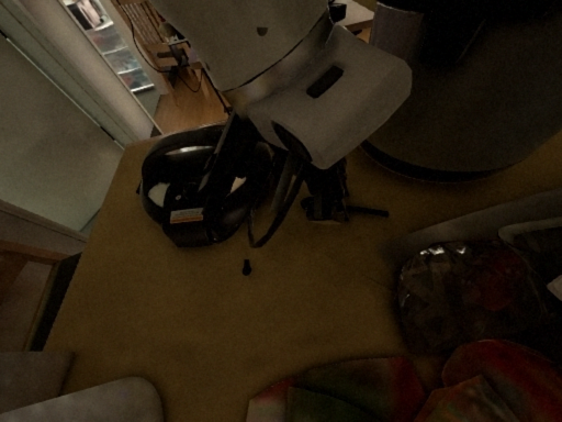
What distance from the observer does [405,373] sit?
188mm

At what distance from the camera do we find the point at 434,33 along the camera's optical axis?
6.25 inches

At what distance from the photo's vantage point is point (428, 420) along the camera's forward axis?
0.492ft

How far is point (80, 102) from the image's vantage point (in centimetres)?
124.1

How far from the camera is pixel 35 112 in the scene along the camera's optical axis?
107.6cm

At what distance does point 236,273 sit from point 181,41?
881mm

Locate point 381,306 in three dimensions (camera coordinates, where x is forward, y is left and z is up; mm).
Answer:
(226, -121, -114)

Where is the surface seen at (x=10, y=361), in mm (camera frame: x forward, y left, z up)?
(191, 274, -152)

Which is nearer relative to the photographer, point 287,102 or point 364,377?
point 287,102

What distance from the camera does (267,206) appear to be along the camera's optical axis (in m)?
0.33

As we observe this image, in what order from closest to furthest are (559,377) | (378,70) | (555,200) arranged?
1. (378,70)
2. (559,377)
3. (555,200)

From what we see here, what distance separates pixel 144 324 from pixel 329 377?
242 mm

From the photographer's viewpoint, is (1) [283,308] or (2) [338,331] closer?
(2) [338,331]

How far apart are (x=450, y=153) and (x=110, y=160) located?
1994mm

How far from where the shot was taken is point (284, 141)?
0.405 feet

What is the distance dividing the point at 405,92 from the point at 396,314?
0.755ft

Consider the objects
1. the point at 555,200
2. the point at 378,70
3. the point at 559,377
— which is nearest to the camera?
the point at 378,70

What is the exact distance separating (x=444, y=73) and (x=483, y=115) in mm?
61

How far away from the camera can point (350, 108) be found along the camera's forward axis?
94mm

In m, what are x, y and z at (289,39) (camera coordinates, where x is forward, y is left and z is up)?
(0.097, -0.004, 0.089)

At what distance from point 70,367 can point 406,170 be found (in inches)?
20.71

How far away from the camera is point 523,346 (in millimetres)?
174

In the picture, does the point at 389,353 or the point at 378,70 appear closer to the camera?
the point at 378,70
